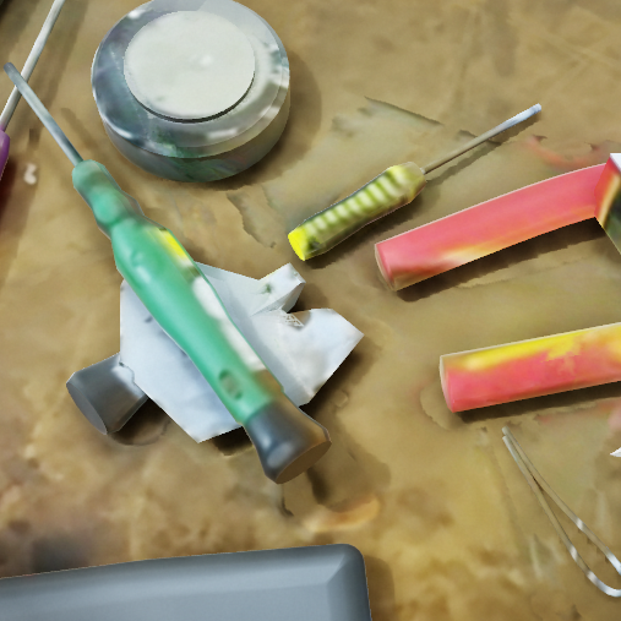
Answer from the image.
Give the depth of the pliers near 586,354 relative to the camera.
Answer:
0.245 meters.
Is the green handled screwdriver near 288,428 in front of the small screwdriver near 343,223, as seen from the camera? Write 1 for yes and 0 for no.
Answer:
1
Length of the straight line joining pixel 274,529 and the pliers near 586,354?
Answer:
0.089 meters.
So how far away from us is the round grey tin near 219,69 in this picture?
Answer:
0.275 meters.
Please tell me the depth of pixel 274,529 as seen from the camera.
Answer:
0.243 meters.
Roughly how far is the green handled screwdriver near 288,428 from the small screwdriver near 343,223 in the actual scene?
Answer:
0.067 meters.
Range to pixel 586,466?
Answer:
0.249 meters.
